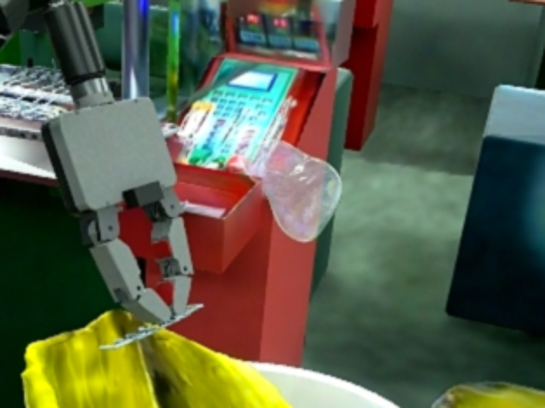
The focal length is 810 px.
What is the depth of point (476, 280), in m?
2.45
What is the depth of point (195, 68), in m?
1.68
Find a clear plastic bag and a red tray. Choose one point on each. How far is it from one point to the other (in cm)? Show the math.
Clear plastic bag: pixel (311, 202), depth ≈ 121.7 cm
Red tray: pixel (228, 231), depth ≈ 118.1 cm
Gap in the image plane ≈ 13.2 cm
Depth gap = 121.7 - 118.1 = 3.6 cm
Total distance = √(gap in the image plane² + depth gap²) = √(13.2² + 3.6²) = 13.7 cm
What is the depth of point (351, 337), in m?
2.38
